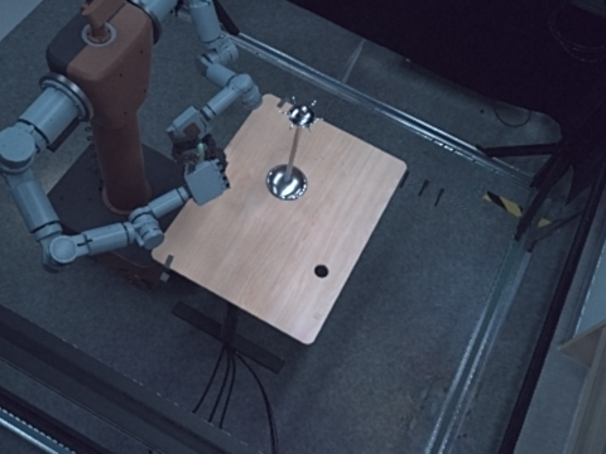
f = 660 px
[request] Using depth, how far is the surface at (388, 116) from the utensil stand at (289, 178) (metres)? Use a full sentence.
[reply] distance from the surface at (388, 116) to the utensil stand at (289, 178) is roughly 1.13 meters
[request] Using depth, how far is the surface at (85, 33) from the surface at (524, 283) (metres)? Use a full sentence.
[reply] distance from the surface at (85, 33) to the surface at (524, 283) is roughly 2.12 meters
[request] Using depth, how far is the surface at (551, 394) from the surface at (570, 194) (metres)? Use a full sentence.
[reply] distance from the surface at (551, 394) to the surface at (570, 194) is roughly 0.91 meters
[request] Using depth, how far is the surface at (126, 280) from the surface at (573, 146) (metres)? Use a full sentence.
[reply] distance from the surface at (126, 280) to the surface at (573, 146) is roughly 1.97 meters
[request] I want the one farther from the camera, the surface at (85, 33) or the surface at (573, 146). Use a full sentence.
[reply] In this photo, of the surface at (85, 33) and the surface at (573, 146), the more distant one is the surface at (573, 146).
